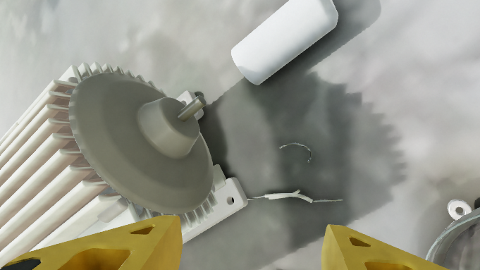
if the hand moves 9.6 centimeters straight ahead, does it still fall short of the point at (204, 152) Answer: yes
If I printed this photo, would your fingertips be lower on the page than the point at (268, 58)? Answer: yes
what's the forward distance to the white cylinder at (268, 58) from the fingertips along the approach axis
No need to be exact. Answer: approx. 22 centimeters
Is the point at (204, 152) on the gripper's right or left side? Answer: left
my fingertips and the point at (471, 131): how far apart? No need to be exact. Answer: approx. 23 centimeters
